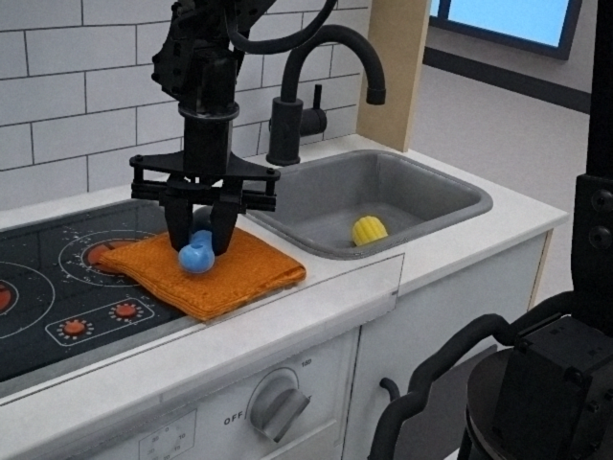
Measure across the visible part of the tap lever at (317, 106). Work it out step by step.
Actual span ≈ 4.8 cm
Edge pixels: (315, 87), (322, 132)
Span in pixels = √((322 − 315)² + (132 − 87)²) = 46 px
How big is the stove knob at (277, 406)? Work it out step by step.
Actual span ≈ 3.9 cm
Edge pixels: (258, 431), (294, 385)
Span in pixels = √((294 − 258)² + (431 − 385)²) = 58 px
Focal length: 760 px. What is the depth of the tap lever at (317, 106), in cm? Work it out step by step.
Depth = focal length × actual span / span in pixels = 760 × 4.8 / 46 = 79.3 cm
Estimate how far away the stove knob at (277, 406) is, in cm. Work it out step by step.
Depth = focal length × actual span / span in pixels = 760 × 3.9 / 58 = 51.1 cm
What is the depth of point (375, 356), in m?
0.606
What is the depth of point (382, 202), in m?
0.856
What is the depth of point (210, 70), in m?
0.469
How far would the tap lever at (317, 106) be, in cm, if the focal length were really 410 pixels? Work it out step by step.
Depth = focal length × actual span / span in pixels = 410 × 4.8 / 46 = 42.8 cm
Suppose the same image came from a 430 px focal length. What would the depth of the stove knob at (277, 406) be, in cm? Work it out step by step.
Depth = focal length × actual span / span in pixels = 430 × 3.9 / 58 = 28.9 cm
